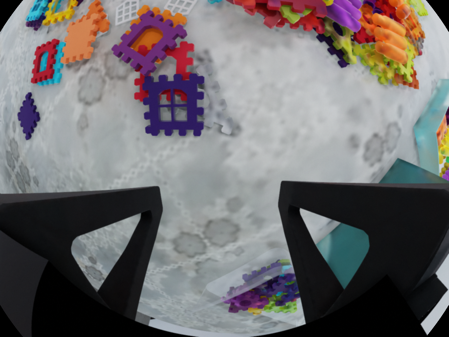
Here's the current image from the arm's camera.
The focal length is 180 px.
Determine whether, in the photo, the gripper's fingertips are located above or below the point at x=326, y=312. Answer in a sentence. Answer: In the photo, the gripper's fingertips are above the point at x=326, y=312.
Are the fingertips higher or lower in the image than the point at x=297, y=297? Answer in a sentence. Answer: The fingertips are higher in the image.
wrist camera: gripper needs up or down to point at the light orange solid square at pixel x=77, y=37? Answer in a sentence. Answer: It has to go up to point at the light orange solid square at pixel x=77, y=37.
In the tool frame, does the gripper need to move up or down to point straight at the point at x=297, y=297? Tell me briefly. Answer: Shift down.
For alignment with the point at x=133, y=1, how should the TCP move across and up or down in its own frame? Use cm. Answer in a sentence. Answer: The offset is 8.0 centimeters to the left and 15.4 centimeters up.
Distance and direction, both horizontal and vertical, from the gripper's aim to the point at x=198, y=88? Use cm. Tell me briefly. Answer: Slide 1.7 centimeters to the left and 5.8 centimeters up.
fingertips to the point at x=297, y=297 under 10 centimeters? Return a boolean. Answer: False
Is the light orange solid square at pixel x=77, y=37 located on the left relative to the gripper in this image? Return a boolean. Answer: True
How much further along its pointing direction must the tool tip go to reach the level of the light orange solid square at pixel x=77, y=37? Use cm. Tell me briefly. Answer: Approximately 5.1 centimeters.
